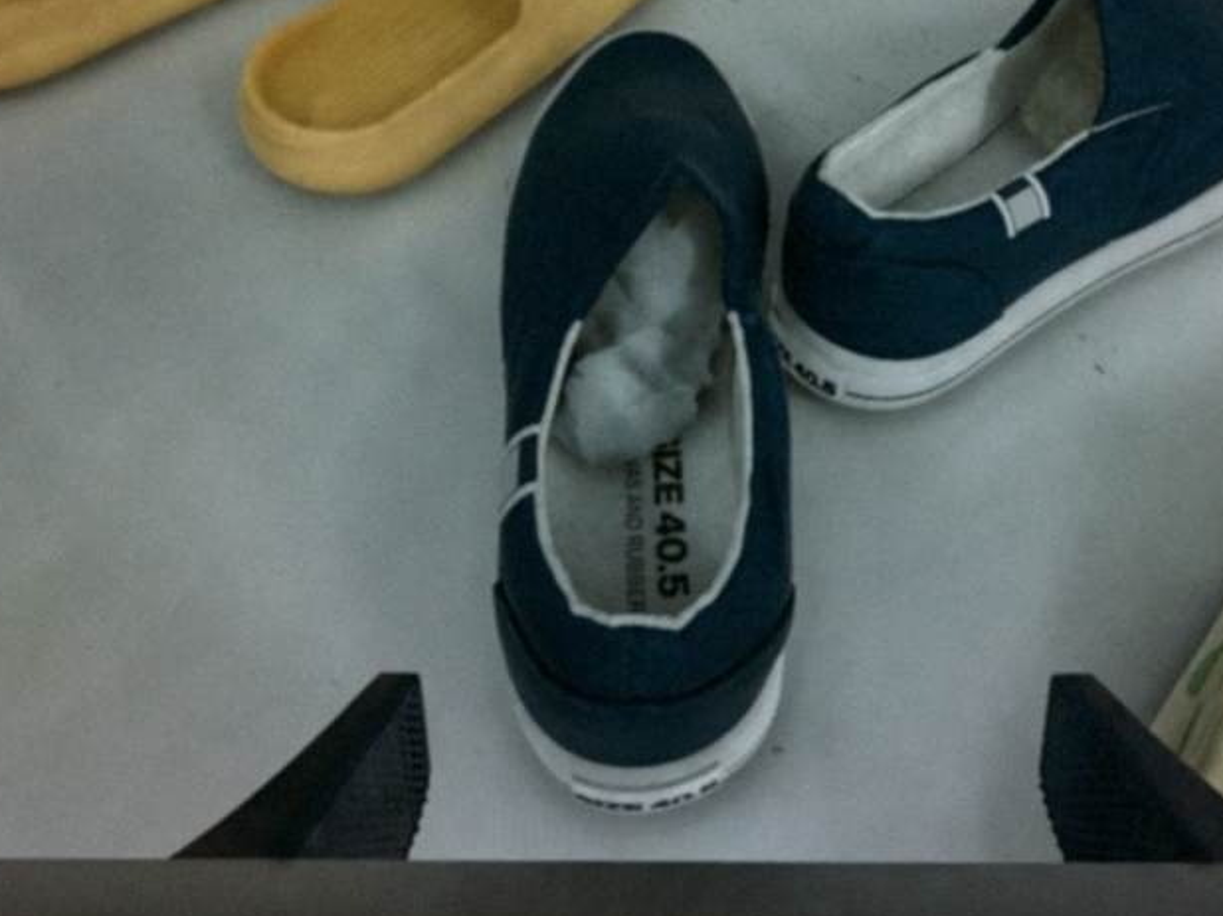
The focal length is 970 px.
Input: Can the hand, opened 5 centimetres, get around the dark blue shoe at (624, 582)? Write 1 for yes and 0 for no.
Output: 0
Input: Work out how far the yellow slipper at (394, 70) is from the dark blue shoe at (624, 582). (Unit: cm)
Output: around 24.4 centimetres
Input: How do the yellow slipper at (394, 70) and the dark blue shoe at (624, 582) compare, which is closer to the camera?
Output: the dark blue shoe
